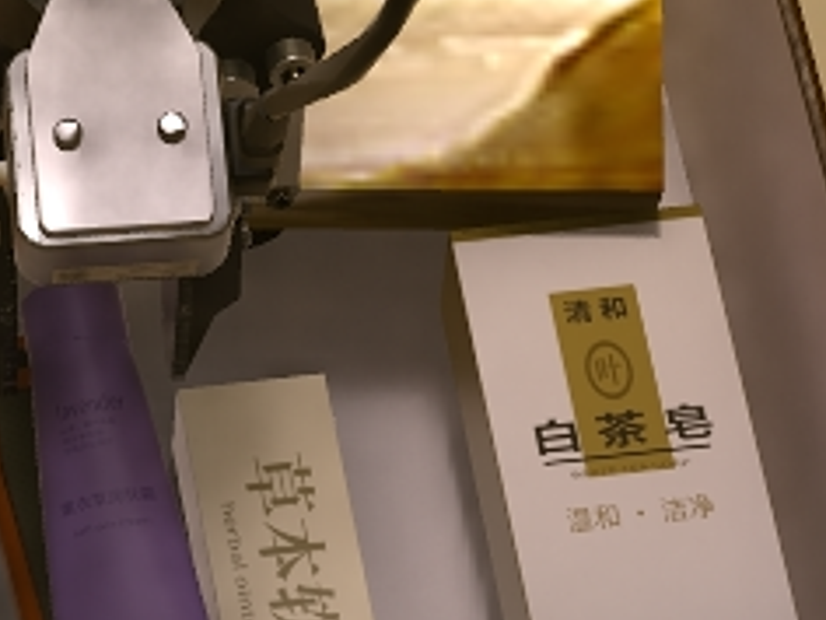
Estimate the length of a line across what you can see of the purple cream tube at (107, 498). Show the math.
True size: about 2.9 cm
Edges: (42, 506), (174, 490)
Size in pixels = sqrt((174 - 42)^2 + (506 - 490)^2) = 133 px
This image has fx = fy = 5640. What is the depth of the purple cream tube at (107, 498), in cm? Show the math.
Distance = focal length * true size / size in pixels = 5640 * 2.9 / 133 = 123.0 cm
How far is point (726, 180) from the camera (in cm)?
126.6
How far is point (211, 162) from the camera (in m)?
1.079
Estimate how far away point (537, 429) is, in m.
1.203
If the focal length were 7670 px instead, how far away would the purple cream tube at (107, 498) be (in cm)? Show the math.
Distance = focal length * true size / size in pixels = 7670 * 2.9 / 133 = 167.2 cm
